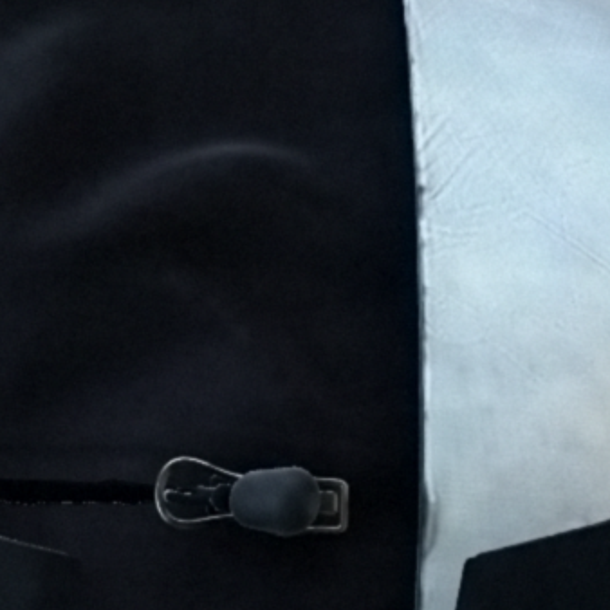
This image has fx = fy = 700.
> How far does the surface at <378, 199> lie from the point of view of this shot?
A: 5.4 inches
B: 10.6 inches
A: 5.4 inches
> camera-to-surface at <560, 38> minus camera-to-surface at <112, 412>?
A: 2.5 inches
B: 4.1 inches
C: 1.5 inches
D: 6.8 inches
C: 1.5 inches
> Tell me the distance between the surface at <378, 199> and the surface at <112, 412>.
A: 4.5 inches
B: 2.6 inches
B: 2.6 inches
